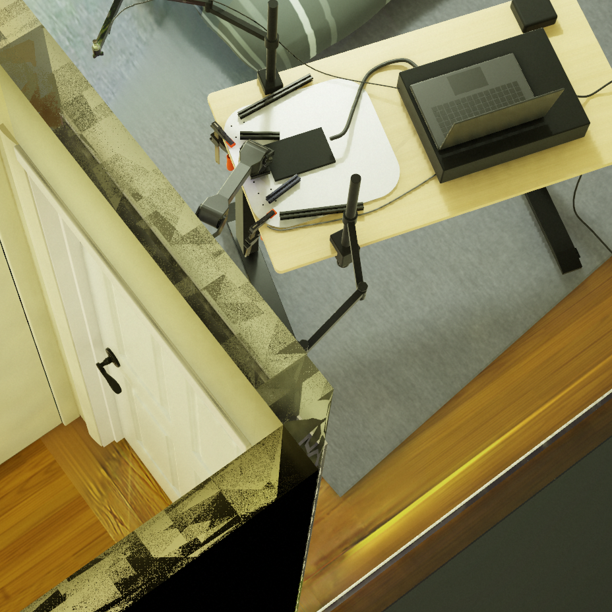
Q1. Looking at this photo, what's the depth of the laptop seen at (480, 88), in feet?
A1. About 14.9 feet.

Q2. At what distance from the camera does the spot at (159, 430) appear, in feet?
A2. About 14.4 feet.

Q3. Depth comparison between the spot at (60, 62) and the spot at (478, 85): which is farther?
A3. The spot at (478, 85).

